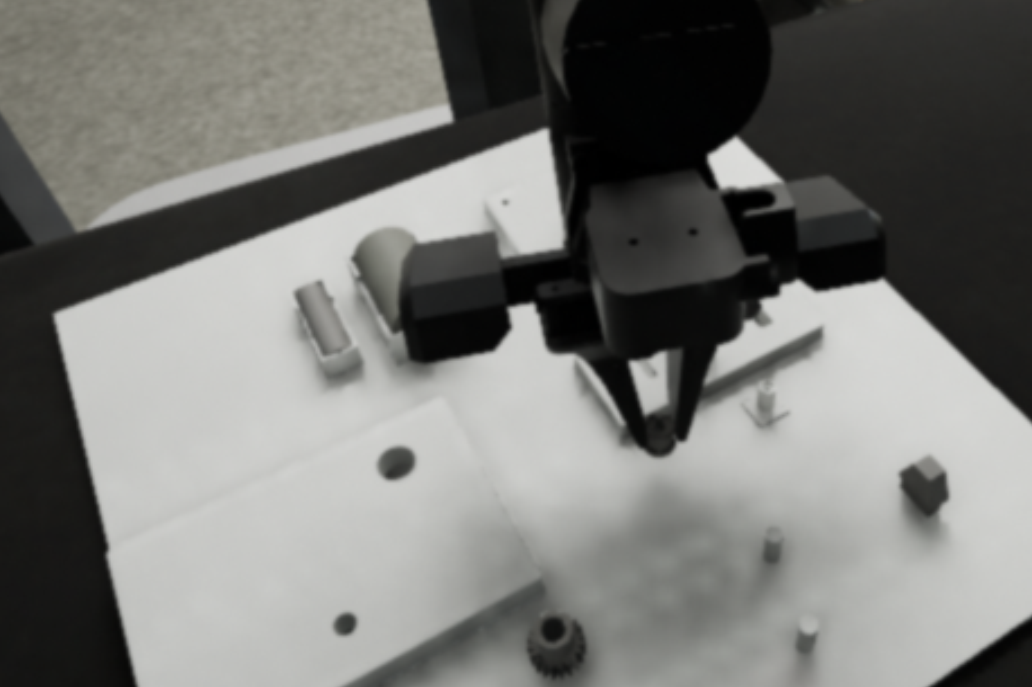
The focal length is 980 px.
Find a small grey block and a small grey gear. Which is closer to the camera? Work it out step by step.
Small grey block: at (920, 476), depth ≈ 41.4 cm
Small grey gear: at (550, 661), depth ≈ 37.6 cm
Comparison: 37.6 < 41.4
Closer to the camera: small grey gear
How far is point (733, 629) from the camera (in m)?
0.394
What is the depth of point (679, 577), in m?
0.409
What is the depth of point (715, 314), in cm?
31.7
